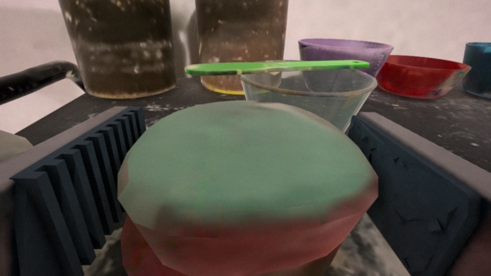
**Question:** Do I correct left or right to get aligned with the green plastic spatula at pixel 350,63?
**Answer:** right

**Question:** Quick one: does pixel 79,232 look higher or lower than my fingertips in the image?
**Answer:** lower

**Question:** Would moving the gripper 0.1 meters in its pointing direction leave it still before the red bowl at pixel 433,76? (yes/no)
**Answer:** yes

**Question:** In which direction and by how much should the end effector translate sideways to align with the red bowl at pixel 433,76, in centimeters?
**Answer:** right 23.1 centimeters

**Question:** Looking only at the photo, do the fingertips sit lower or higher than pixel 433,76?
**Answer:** lower

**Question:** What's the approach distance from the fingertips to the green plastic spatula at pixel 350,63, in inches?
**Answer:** 4.9 inches

